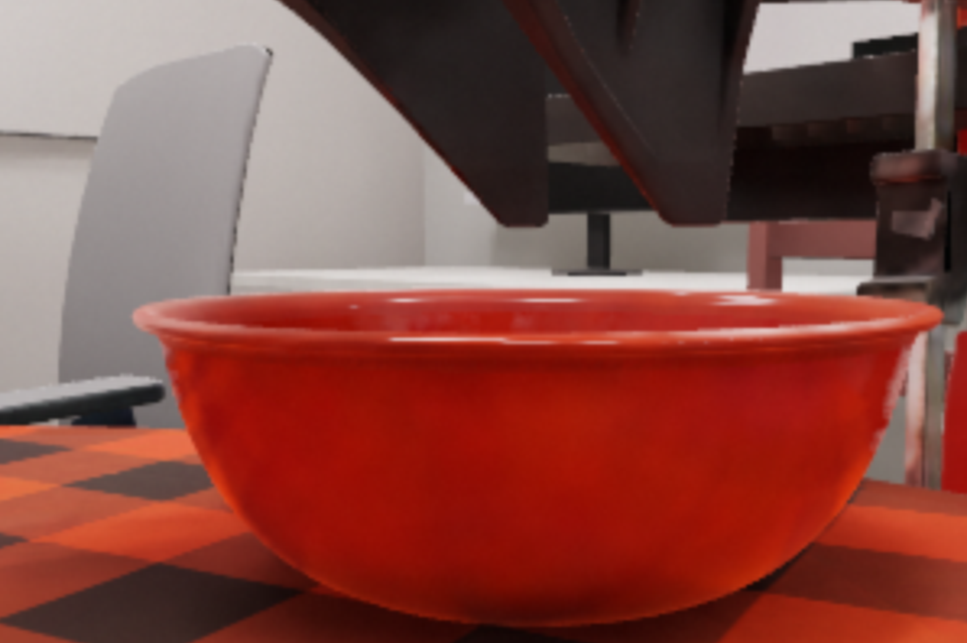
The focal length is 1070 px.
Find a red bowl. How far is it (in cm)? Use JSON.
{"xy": [598, 501], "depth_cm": 16.3}
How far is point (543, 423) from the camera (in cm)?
15.7
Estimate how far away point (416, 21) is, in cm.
24.9
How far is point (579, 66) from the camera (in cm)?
17.8
